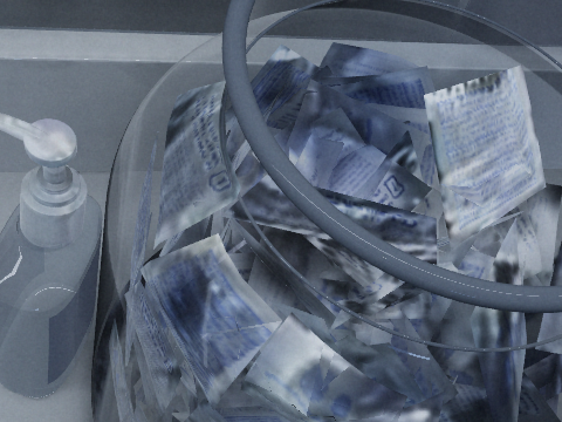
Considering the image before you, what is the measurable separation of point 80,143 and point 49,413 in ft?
0.49

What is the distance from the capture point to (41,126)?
341mm

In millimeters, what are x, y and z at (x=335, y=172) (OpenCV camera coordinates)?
(22, -15, 367)

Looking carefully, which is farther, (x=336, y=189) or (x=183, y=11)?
(x=183, y=11)

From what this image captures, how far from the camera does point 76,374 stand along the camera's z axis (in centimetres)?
47.4

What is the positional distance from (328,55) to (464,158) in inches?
3.09

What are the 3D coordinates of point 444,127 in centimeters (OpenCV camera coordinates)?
(6.2, -3.2, 35.1)

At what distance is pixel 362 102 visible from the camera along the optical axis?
1.306 feet

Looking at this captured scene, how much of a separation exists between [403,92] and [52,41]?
0.601 ft

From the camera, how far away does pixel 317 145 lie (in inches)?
14.43

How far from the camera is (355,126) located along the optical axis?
37.9cm

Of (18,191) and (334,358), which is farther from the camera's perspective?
(18,191)

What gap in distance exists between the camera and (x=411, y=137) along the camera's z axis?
15.21 inches

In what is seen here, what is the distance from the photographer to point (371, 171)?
1.194 ft

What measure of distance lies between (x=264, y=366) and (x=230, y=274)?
30mm

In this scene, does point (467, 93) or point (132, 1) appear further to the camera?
point (132, 1)

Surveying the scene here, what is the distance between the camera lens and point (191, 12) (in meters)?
0.47
